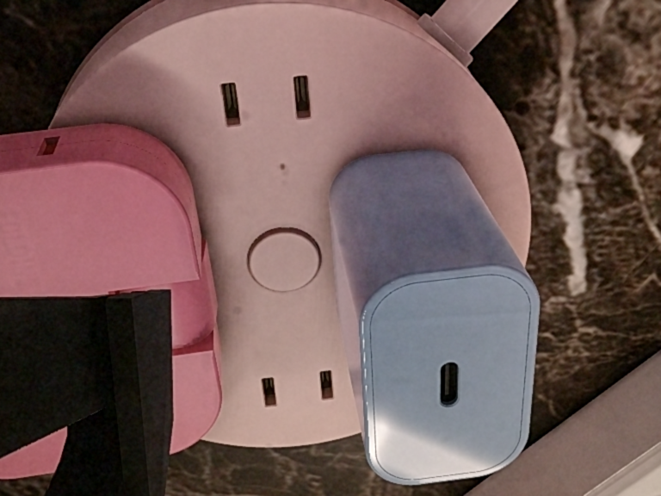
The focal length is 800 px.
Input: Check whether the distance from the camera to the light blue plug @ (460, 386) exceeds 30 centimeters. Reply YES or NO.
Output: NO
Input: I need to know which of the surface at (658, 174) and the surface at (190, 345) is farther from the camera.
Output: surface at (658, 174)
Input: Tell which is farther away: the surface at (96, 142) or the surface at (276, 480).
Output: surface at (276, 480)
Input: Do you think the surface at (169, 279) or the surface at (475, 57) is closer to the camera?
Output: surface at (169, 279)
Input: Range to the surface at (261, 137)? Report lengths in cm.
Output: 14.4
